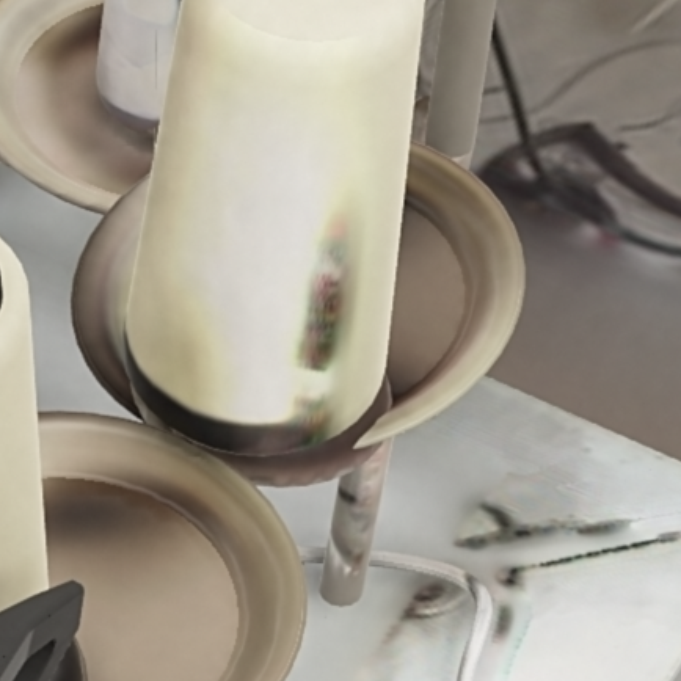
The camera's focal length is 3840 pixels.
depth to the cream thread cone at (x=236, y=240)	96 centimetres
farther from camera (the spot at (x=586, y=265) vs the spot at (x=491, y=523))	the spot at (x=586, y=265)
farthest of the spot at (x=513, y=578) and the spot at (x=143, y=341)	the spot at (x=513, y=578)
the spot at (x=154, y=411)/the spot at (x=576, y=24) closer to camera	the spot at (x=154, y=411)
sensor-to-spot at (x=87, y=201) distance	113 centimetres
